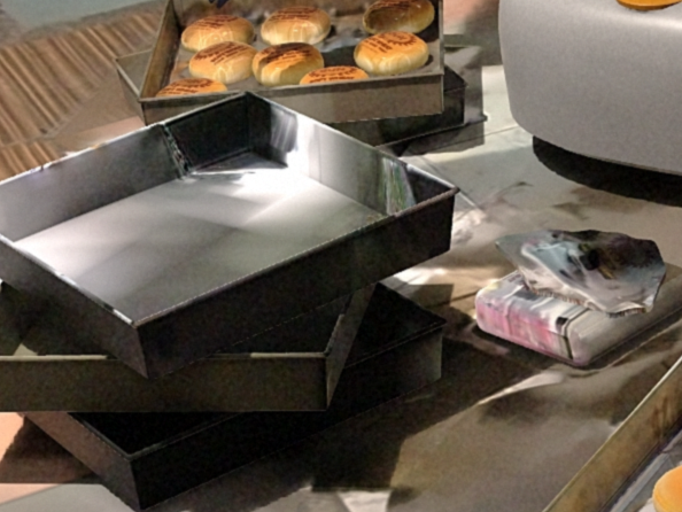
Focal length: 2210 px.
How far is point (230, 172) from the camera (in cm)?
257.7
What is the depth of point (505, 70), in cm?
280.0
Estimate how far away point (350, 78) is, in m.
2.922
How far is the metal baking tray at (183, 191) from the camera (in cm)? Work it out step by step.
True span ≈ 42.3 cm
Edges: (31, 298), (394, 157)
Span in the image = √((394 − 31)² + (298 − 157)²) = 389 px
Distance from the camera = focal length × true span / span in the image = 2210 × 42.3 / 389 = 240.3 cm
